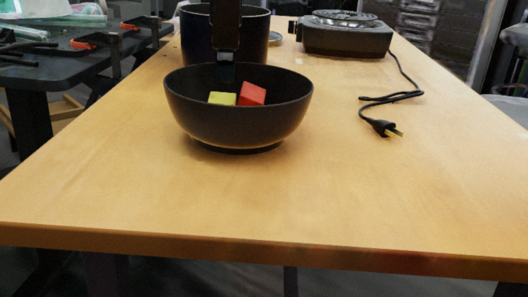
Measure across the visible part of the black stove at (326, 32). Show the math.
True size ≈ 22.1 cm
Opposite edges: (288, 29), (391, 38)
Size in the image = sqrt((391 - 288)^2 + (38 - 29)^2) = 103 px
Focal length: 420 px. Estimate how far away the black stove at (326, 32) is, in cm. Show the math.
Distance from the camera = focal length * true size / size in the image = 420 * 22.1 / 103 = 90.1 cm
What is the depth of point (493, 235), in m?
0.350
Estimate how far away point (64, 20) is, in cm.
97.1
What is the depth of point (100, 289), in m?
0.458
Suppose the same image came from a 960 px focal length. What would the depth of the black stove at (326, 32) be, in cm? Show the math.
Distance from the camera = focal length * true size / size in the image = 960 * 22.1 / 103 = 206.0 cm
